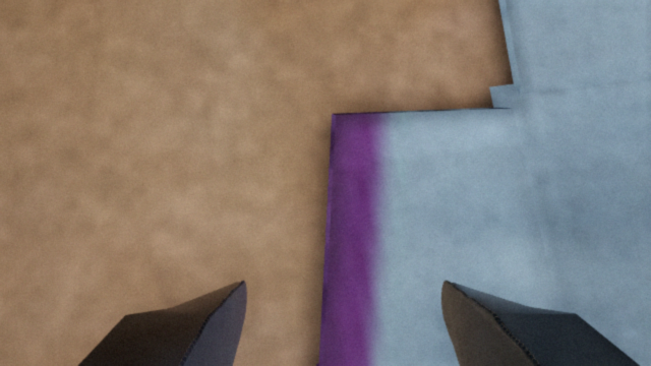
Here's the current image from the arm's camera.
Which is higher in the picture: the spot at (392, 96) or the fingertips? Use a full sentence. In the picture, the spot at (392, 96) appears higher than the fingertips.
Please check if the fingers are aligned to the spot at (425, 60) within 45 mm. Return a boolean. false
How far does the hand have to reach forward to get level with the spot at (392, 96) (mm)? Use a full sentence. The forward distance from the fingertips along the approach axis to the spot at (392, 96) is 63 mm.
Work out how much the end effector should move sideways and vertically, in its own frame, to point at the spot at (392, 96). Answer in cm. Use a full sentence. In the tool frame, pointing the fingers straight at the spot at (392, 96) calls for a shift of 1.7 cm to the right and 4.0 cm up.
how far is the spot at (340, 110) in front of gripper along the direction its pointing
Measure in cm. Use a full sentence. The gripper's remaining advance to be level with the spot at (340, 110) is 6.1 cm.
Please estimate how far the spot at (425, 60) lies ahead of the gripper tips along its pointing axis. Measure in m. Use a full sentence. The spot at (425, 60) lies ahead of the gripper tips, along the gripper axis, by 0.067 m.
